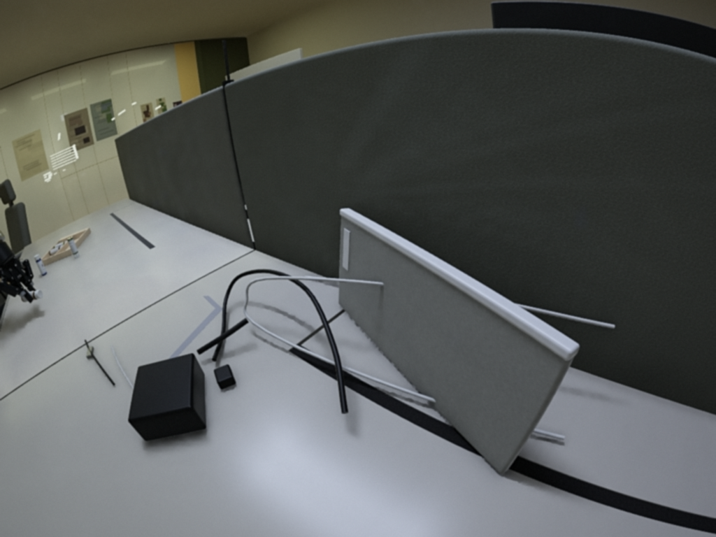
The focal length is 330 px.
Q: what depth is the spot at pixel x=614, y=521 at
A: about 171 mm
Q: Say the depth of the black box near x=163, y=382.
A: about 337 mm
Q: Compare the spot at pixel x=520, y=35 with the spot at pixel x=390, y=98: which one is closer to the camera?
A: the spot at pixel x=520, y=35
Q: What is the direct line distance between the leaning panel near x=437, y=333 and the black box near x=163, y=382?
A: about 329 mm
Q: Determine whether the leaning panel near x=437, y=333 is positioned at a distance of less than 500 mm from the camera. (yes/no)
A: yes
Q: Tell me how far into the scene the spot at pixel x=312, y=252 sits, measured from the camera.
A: about 618 mm
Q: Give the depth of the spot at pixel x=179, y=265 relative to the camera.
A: about 728 mm
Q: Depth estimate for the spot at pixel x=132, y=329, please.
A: about 508 mm
